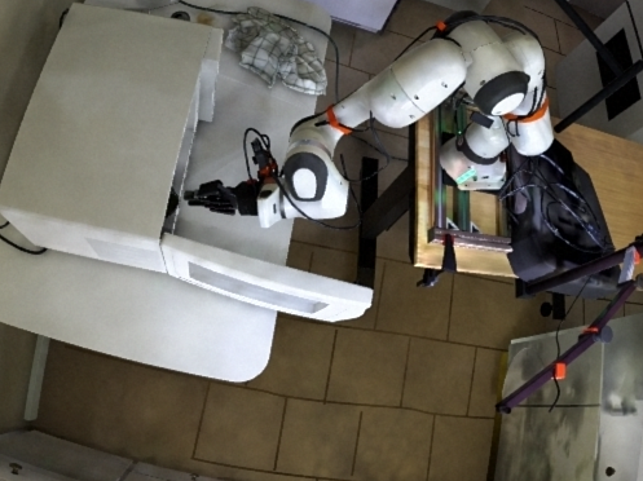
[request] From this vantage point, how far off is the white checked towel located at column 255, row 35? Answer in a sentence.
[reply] The distance between the lens and the white checked towel located at column 255, row 35 is 1.41 meters.
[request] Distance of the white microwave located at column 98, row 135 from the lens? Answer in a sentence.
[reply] Relative to the camera, the white microwave located at column 98, row 135 sits at a depth of 0.95 meters.
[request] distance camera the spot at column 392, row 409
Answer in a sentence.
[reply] From the viewpoint of this photo, the spot at column 392, row 409 is 2.01 meters away.
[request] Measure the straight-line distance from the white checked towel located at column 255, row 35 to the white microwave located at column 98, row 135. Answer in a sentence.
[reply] The white microwave located at column 98, row 135 lies at a distance from the white checked towel located at column 255, row 35 of about 0.66 meters.
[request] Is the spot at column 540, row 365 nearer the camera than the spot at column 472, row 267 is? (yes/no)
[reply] no
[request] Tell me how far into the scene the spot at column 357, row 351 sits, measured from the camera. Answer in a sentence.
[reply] The distance from the camera to the spot at column 357, row 351 is 2.04 meters.
